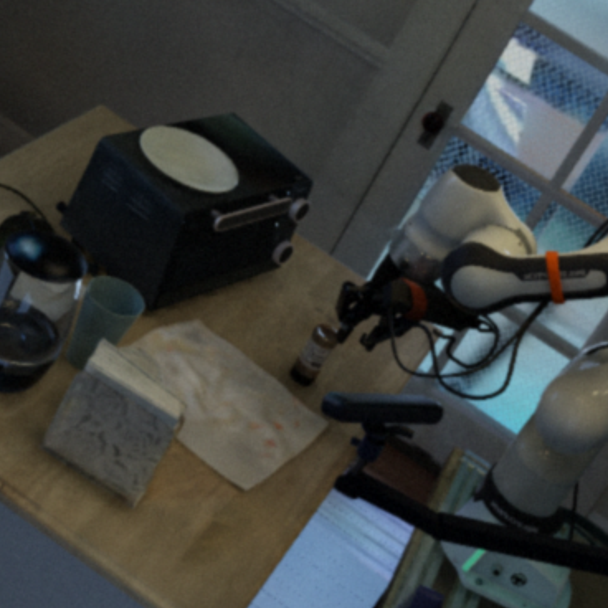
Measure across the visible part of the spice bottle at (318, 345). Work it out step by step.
Real size ~ 9.0 cm
Endpoints: (302, 374), (330, 327)
Size in the image = sqrt((330 - 302)**2 + (374 - 327)**2) = 55 px
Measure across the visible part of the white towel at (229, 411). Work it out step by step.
Real size ~ 30.2 cm
Endpoints: (140, 338), (289, 460)
Size in the image = sqrt((289 - 140)**2 + (460 - 338)**2) = 193 px
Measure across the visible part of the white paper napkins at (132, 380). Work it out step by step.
Real size ~ 14.3 cm
Endpoints: (92, 354), (182, 412)
Size in the image = sqrt((182 - 92)**2 + (412 - 354)**2) = 107 px
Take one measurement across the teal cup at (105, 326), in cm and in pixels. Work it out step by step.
Real size ~ 7.6 cm
Endpoints: (77, 317), (126, 333)
Size in the image = sqrt((126 - 77)**2 + (333 - 317)**2) = 52 px
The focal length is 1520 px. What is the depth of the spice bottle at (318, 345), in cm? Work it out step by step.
Depth = focal length * real size / size in the image = 1520 * 9.0 / 55 = 248.7 cm
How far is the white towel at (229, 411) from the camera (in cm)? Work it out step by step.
Depth = focal length * real size / size in the image = 1520 * 30.2 / 193 = 237.8 cm
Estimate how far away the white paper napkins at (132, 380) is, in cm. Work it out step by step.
Depth = focal length * real size / size in the image = 1520 * 14.3 / 107 = 203.1 cm
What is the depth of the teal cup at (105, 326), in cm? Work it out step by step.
Depth = focal length * real size / size in the image = 1520 * 7.6 / 52 = 222.2 cm
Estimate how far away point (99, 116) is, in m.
2.92
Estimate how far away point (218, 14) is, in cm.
391.5
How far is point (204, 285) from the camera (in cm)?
251.8
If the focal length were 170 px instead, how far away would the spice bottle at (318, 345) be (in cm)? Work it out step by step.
Depth = focal length * real size / size in the image = 170 * 9.0 / 55 = 27.8 cm
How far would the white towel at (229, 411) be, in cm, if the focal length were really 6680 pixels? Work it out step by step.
Depth = focal length * real size / size in the image = 6680 * 30.2 / 193 = 1045.3 cm
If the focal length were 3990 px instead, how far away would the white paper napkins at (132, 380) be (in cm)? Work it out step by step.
Depth = focal length * real size / size in the image = 3990 * 14.3 / 107 = 533.2 cm
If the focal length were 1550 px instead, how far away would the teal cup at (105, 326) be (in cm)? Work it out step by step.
Depth = focal length * real size / size in the image = 1550 * 7.6 / 52 = 226.5 cm
